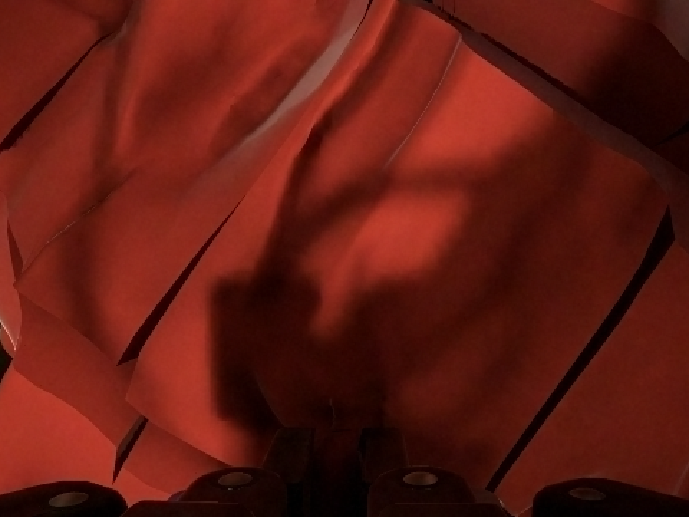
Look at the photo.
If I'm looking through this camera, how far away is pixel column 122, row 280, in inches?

Roughly 6.4in

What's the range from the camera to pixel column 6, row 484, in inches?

Roughly 7.4in

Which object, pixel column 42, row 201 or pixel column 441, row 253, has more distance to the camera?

Pixel column 42, row 201

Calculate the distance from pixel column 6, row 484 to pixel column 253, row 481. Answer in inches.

Roughly 4.5in

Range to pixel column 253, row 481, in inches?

Roughly 3.8in

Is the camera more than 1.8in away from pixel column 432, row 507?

Yes

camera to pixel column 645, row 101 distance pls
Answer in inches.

Roughly 6.5in

